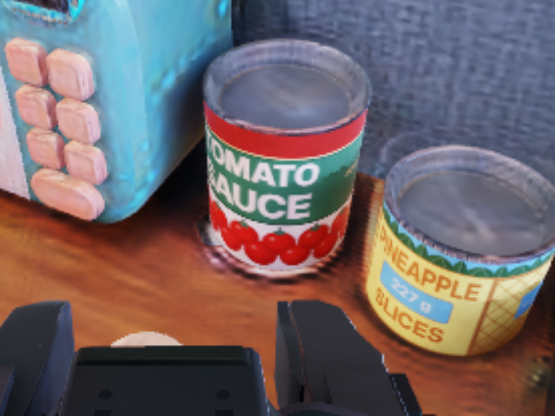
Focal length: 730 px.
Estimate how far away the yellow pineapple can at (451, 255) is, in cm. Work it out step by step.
True span ≈ 8.6 cm
Opposite edges: (411, 343), (500, 152)
Span in the image = √((500 − 411)² + (343 − 152)²) = 211 px
Distance = focal length × true span ÷ span in the image = 730 × 8.6 ÷ 211 = 29.8 cm
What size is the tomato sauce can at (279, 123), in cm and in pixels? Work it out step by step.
True span ≈ 10.3 cm
Opposite edges: (253, 266), (295, 40)
Span in the image = √((295 − 253)² + (266 − 40)²) = 230 px
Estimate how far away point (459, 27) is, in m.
0.302
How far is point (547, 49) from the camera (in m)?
0.289
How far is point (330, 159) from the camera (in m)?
0.288
